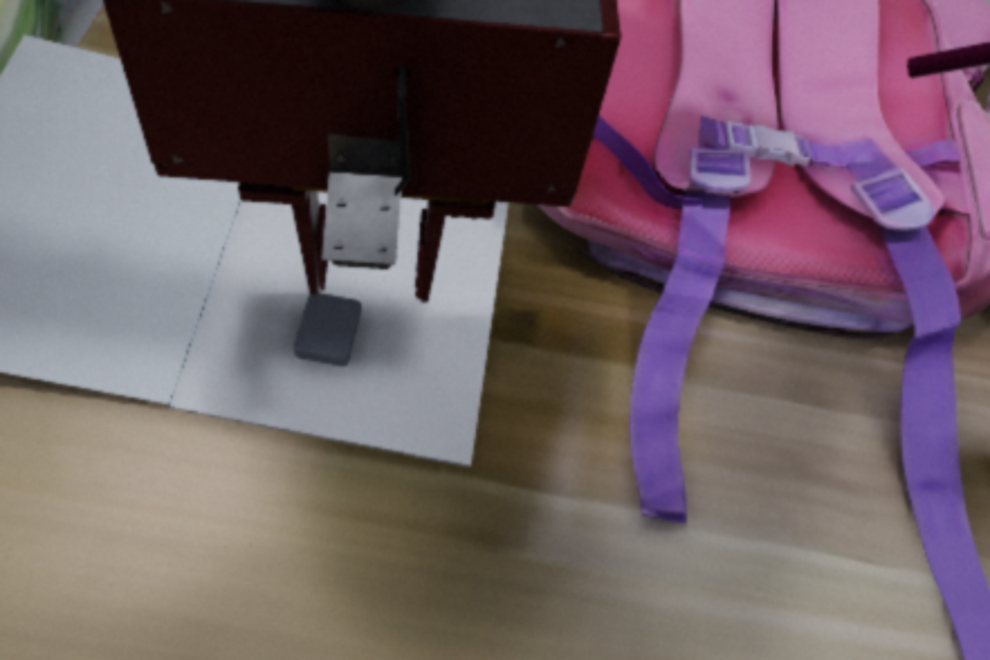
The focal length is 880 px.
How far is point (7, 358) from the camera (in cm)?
41.9
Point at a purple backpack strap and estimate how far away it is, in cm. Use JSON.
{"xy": [957, 582], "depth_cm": 43.0}
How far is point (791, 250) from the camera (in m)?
0.483
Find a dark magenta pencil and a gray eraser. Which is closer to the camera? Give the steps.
Dark magenta pencil: at (935, 66), depth ≈ 33.5 cm
Gray eraser: at (328, 342), depth ≈ 44.3 cm
Compare the depths: 33.5 < 44.3
Answer: dark magenta pencil
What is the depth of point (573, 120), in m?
0.306
